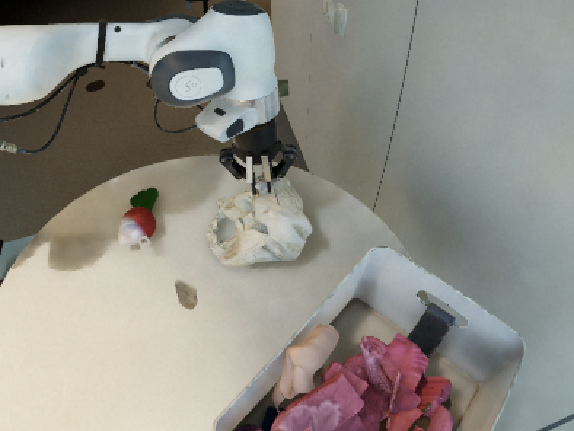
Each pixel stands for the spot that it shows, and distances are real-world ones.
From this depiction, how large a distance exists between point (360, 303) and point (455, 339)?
191 millimetres

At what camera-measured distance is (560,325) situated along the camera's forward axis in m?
0.609

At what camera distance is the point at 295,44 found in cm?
231.8

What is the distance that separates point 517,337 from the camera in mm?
491

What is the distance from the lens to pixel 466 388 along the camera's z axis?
59.2 centimetres

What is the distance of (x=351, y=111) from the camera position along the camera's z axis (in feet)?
5.260

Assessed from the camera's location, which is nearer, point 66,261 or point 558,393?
point 558,393

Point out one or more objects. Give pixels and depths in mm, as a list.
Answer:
- black eraser block (431, 316): 559 mm
- plush radish (142, 226): 737 mm
- pink cloth (334, 422): 419 mm
- peach cloth (321, 339): 494 mm

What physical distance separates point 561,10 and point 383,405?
691mm

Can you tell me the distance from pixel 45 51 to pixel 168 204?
0.506 meters

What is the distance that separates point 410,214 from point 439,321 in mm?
721

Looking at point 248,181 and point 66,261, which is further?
point 66,261

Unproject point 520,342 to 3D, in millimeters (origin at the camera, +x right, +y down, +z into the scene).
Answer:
(350, 181, 487)

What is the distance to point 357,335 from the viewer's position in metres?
0.661

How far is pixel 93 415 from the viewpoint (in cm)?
53.9

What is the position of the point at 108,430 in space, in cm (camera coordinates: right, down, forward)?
(-28.8, 35.3, 52.5)

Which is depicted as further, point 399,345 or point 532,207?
point 532,207

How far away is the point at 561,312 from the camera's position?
1.988 ft
